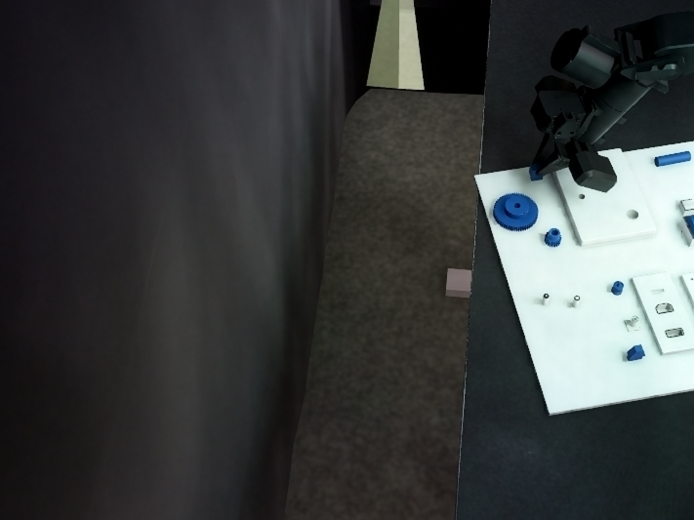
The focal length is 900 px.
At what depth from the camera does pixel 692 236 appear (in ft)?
3.988

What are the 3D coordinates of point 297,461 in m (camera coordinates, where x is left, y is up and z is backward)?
(0.110, -0.448, -2.003)

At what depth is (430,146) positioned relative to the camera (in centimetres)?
250.2

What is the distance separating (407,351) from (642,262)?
3.229ft

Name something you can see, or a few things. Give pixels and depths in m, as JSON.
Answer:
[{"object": "large blue gear", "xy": [512, 217], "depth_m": 1.255}]

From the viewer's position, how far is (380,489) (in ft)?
6.427

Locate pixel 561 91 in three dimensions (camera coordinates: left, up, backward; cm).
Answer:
(-28.4, 22.3, -119.4)

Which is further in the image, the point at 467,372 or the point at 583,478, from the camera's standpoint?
the point at 467,372

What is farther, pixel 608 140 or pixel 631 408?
pixel 608 140

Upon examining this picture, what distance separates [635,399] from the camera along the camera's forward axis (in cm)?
111.1

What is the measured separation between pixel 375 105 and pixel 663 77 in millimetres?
1536

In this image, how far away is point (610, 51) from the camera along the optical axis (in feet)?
3.662

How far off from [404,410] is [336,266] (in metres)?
0.429

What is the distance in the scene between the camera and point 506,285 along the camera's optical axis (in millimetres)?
1216

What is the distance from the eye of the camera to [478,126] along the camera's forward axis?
253.6cm

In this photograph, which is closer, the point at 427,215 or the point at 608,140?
the point at 608,140

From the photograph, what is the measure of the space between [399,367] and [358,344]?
11.4 centimetres

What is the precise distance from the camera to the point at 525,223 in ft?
4.108
